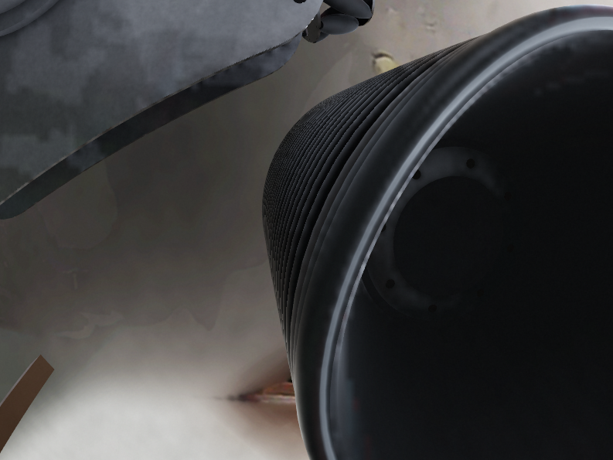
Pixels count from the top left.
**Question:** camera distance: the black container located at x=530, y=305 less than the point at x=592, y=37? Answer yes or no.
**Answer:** No

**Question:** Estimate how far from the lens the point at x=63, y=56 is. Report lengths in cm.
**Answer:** Roughly 26.3 cm

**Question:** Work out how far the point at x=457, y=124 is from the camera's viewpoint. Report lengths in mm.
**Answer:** Roughly 251 mm

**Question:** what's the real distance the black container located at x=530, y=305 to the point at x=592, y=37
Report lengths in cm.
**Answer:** Roughly 26.8 cm

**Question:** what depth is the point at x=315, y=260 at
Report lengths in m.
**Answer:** Roughly 0.125 m

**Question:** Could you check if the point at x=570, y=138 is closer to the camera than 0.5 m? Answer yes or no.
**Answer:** Yes

